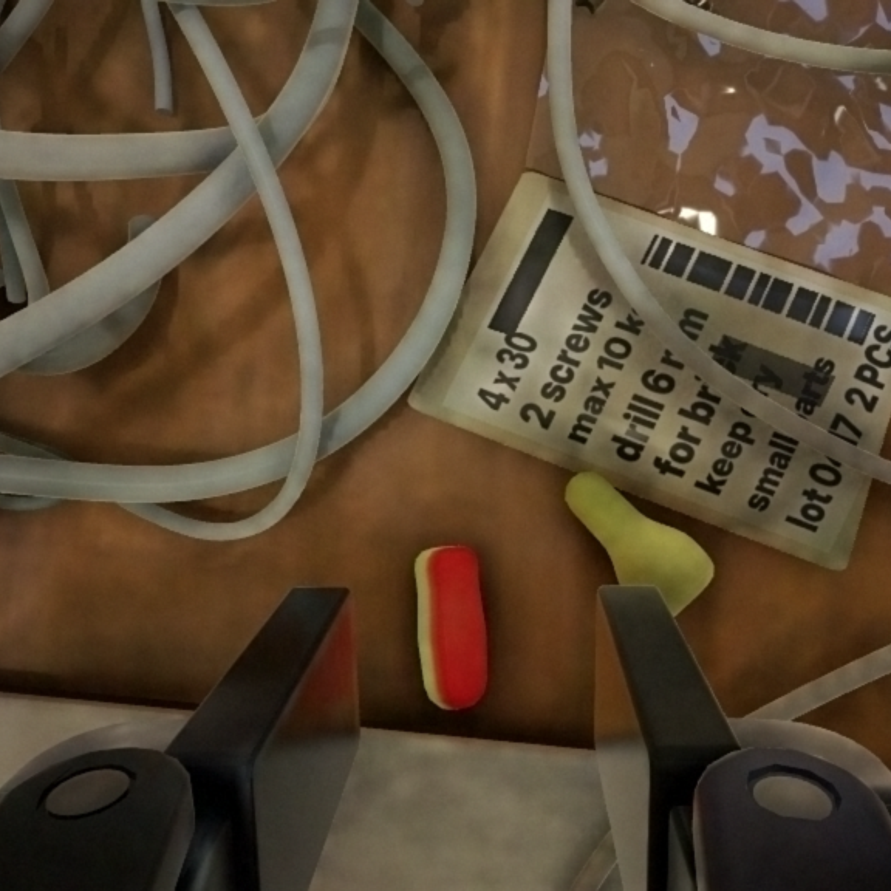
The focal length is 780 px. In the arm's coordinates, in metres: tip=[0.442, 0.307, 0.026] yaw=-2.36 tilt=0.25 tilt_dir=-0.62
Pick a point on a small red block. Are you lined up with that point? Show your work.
Small red block: pixel (461, 638)
Going straight down, the gripper lands at: (496, 616)
Gap right in the picture ~ -0.005 m
Gap up in the picture ~ -0.002 m
Picture right, in the arm's axes = (cos(yaw), sin(yaw)) = (cos(-2.36), sin(-2.36)) = (-0.710, -0.704)
Picture up, in the arm's axes = (-sin(yaw), cos(yaw)) = (0.704, -0.710)
Move = gap right * picture right + gap up * picture up = -0.005 * (-0.710, -0.704) + (-0.002) * (0.704, -0.710) = (0.002, 0.005) m
Goal = tip + move = (0.442, 0.307) + (0.002, 0.005) = (0.444, 0.312) m
Length of the move = sqrt(0.002**2 + 0.005**2) = 0.005 m
Lined up (within 0.02 m)? 0.005 < 0.02, so yes
